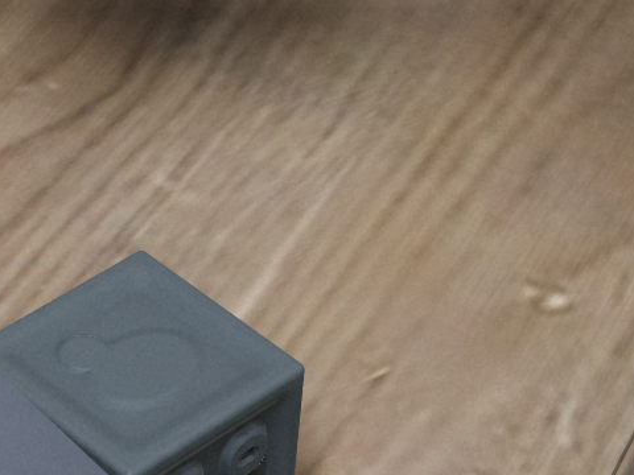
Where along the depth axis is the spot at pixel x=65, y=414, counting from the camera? ~66 centimetres
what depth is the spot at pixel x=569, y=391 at ~75 centimetres
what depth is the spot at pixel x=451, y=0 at ~88 centimetres
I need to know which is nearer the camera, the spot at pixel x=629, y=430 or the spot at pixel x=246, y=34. the spot at pixel x=629, y=430
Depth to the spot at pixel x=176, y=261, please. ~78 centimetres
